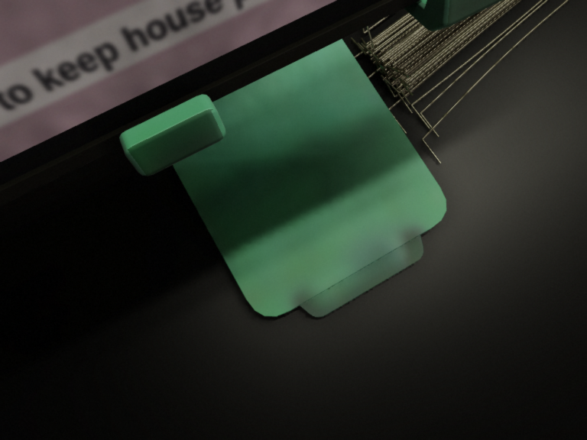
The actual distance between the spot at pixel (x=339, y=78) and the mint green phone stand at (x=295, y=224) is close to 4.8 centimetres.
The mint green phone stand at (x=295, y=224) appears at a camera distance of 14.0 centimetres.
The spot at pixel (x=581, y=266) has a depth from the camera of 14.1 centimetres.
